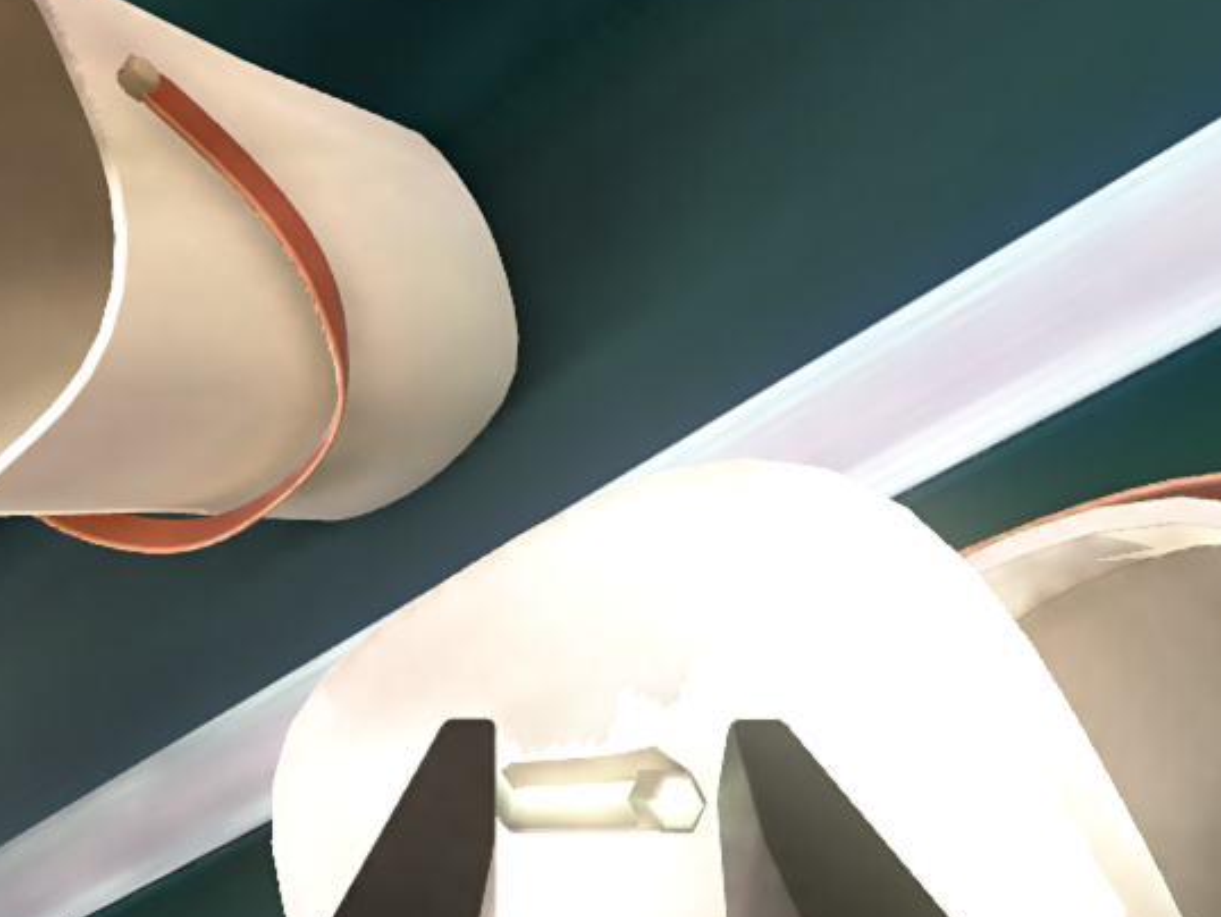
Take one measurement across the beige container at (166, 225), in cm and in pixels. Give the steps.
Physical size: about 11.2 cm
Opposite edges: (29, 515), (242, 59)
Size in the image = sqrt((242 - 29)^2 + (515 - 59)^2) = 503 px
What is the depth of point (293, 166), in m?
0.293
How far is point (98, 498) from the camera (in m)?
0.298
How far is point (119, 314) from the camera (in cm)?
24.4
